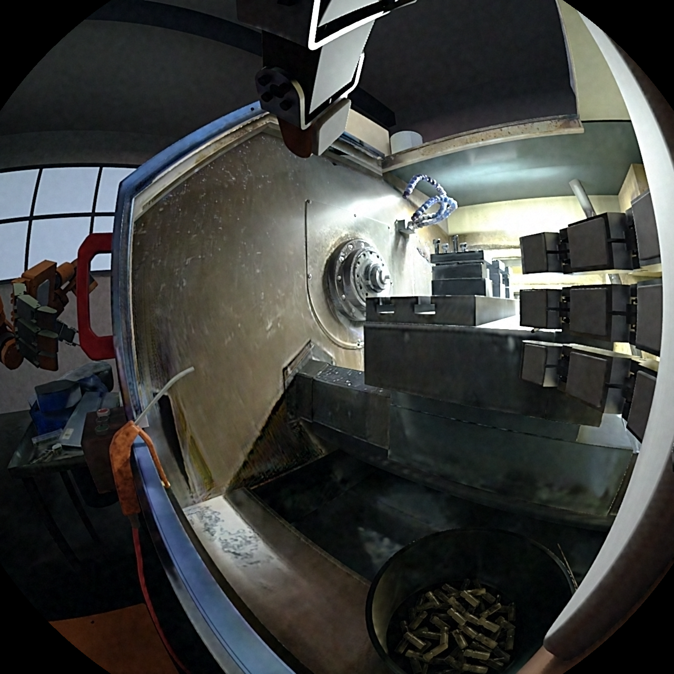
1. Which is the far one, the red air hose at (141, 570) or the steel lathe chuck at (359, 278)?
The steel lathe chuck.
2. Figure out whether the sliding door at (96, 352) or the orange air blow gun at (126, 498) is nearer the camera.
The orange air blow gun.
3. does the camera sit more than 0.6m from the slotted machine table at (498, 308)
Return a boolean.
False
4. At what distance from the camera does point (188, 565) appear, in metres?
0.122m.
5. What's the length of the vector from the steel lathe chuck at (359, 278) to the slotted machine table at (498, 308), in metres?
0.335m.
